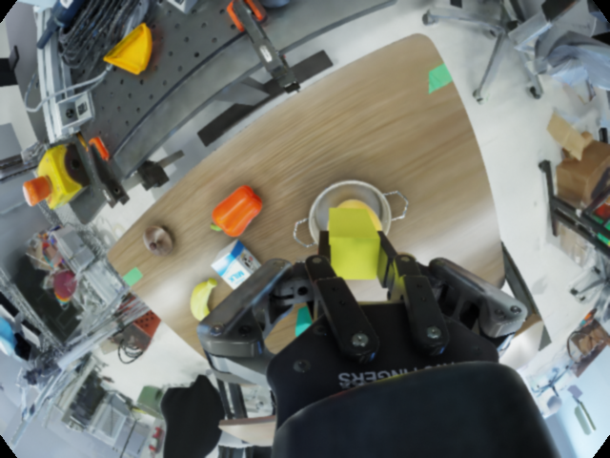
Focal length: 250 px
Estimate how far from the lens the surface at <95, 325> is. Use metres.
0.838 m
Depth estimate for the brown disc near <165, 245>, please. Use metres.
0.341 m
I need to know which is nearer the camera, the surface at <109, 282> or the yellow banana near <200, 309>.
the yellow banana near <200, 309>
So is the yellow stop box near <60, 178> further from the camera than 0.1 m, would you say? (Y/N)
Y
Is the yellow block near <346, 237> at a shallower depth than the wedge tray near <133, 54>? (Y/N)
Y
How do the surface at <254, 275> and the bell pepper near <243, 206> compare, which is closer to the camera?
the surface at <254, 275>
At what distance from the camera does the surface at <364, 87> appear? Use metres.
0.255 m
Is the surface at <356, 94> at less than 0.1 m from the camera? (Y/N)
N
